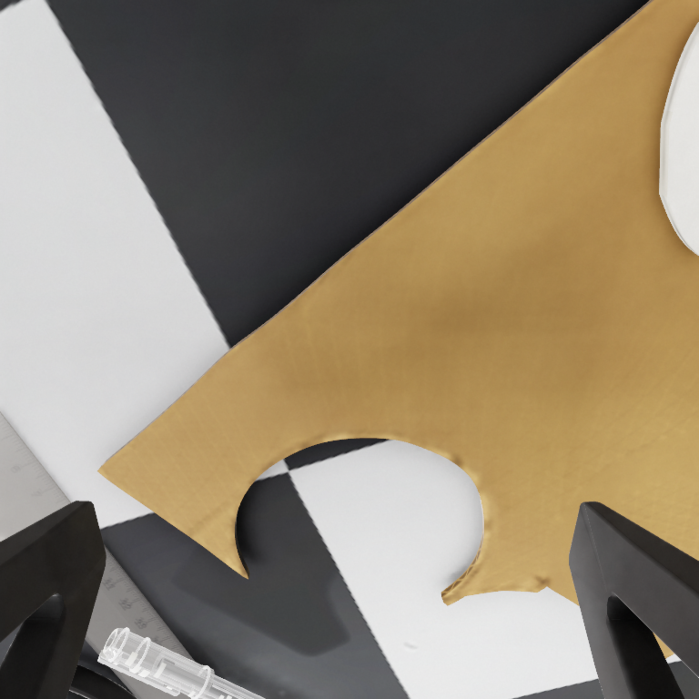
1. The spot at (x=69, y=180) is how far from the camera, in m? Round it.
0.13
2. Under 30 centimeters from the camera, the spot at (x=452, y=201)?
yep
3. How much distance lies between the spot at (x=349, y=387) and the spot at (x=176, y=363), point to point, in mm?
46
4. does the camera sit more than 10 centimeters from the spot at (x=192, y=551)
yep
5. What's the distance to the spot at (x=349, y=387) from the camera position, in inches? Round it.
6
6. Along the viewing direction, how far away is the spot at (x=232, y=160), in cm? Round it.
13
